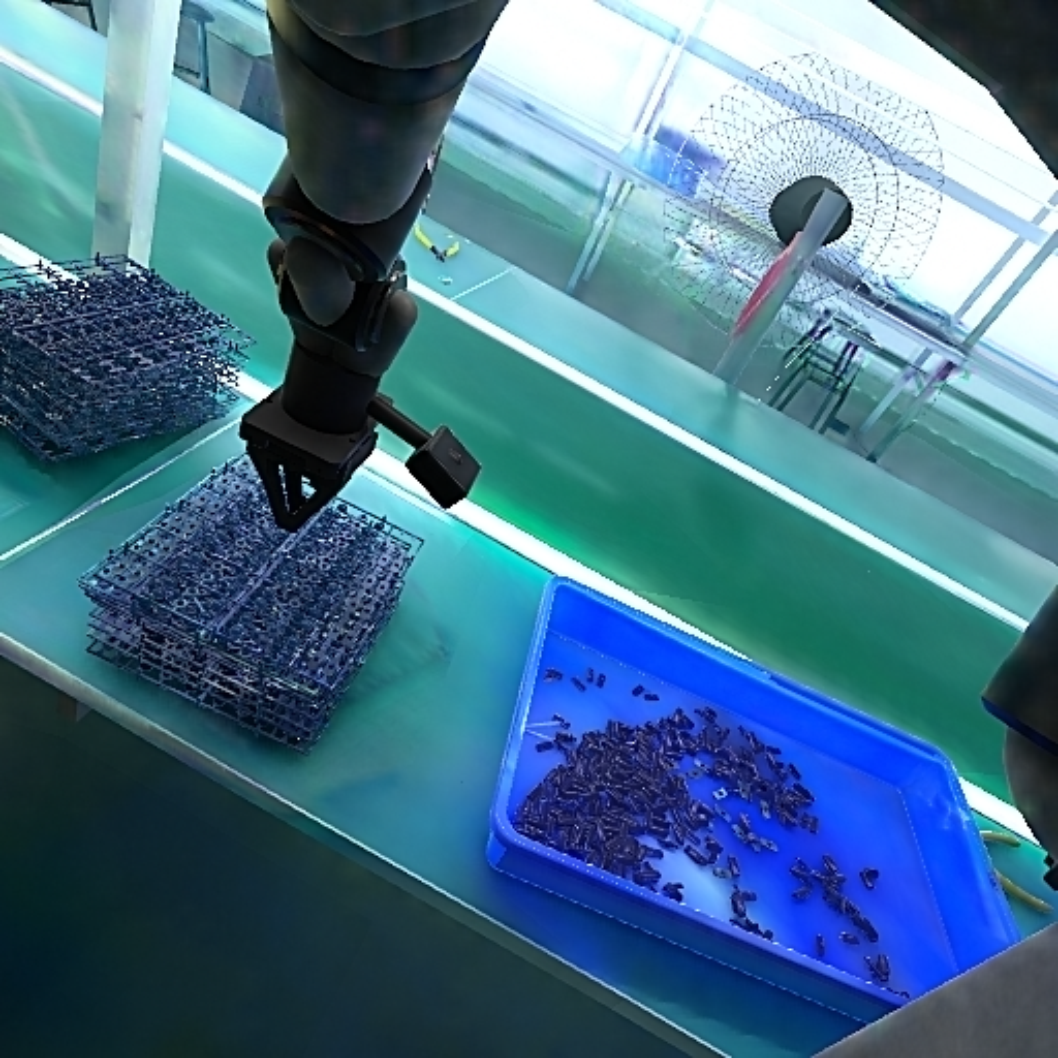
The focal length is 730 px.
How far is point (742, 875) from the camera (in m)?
0.61
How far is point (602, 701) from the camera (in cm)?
69.2
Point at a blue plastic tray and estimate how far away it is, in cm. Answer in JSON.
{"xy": [957, 904], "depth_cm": 65.3}
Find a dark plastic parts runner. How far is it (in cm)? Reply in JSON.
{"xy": [232, 587], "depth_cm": 51.2}
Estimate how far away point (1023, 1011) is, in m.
0.28
